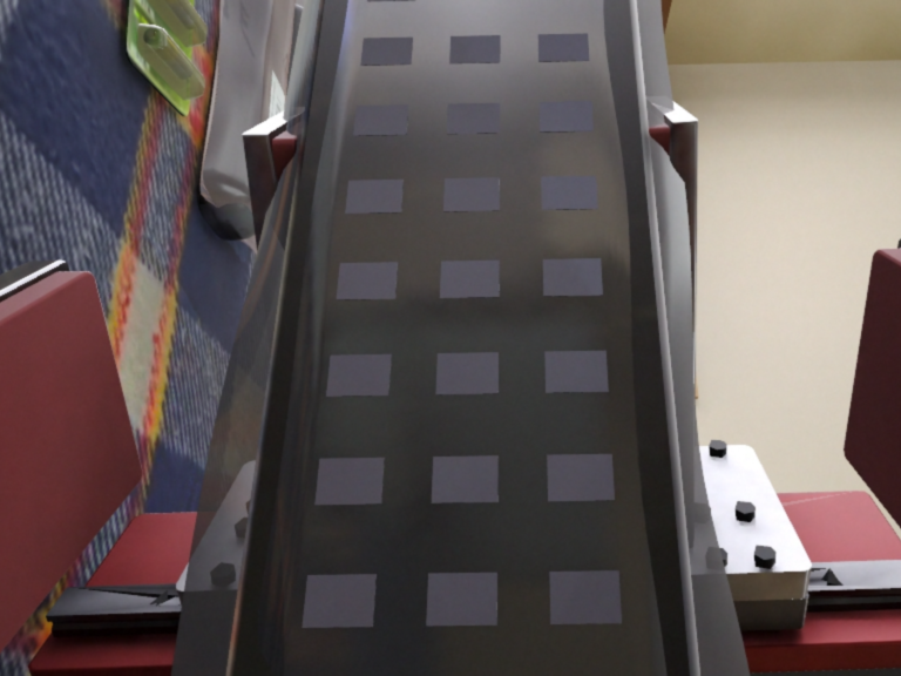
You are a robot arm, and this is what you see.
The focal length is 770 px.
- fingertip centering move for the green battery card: 11.9 cm left and 2.5 cm up.
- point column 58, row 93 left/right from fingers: 12.8 cm left.
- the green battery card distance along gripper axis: 21.5 cm.
